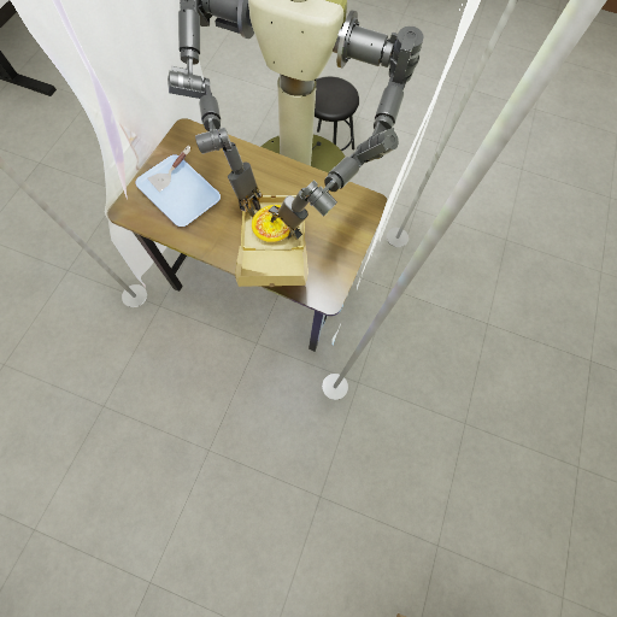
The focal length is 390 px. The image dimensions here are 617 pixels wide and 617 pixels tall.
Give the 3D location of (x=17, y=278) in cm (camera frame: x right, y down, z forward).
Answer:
(-168.2, -17.1, 223.1)

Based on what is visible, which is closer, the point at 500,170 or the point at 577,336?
the point at 577,336

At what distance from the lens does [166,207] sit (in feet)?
5.163

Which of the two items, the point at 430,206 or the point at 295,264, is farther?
the point at 430,206

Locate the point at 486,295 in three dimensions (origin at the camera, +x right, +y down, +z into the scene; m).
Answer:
(1.065, -0.076, 2.312)

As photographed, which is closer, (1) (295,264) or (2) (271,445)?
(1) (295,264)

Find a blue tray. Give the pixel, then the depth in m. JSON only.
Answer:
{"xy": [187, 183], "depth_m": 1.619}

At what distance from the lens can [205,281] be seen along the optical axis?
227.2 centimetres

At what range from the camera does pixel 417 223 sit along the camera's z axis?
2.471 meters

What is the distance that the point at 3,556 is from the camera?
175.9cm

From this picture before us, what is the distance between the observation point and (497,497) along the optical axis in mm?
1928

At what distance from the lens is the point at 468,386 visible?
6.945 ft

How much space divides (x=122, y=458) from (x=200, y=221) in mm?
1257

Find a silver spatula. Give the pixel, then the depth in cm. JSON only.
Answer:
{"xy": [156, 178], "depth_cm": 161.7}

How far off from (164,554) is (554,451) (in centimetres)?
200.5

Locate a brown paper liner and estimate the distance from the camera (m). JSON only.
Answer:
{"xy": [259, 245], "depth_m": 1.524}

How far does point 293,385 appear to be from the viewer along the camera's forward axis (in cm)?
208.1

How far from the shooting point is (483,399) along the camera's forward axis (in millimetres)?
2095

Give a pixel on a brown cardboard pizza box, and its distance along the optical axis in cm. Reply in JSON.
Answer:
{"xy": [283, 263], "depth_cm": 141.6}

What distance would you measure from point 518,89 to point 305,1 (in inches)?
46.24

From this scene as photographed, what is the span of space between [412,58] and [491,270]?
58.14 inches
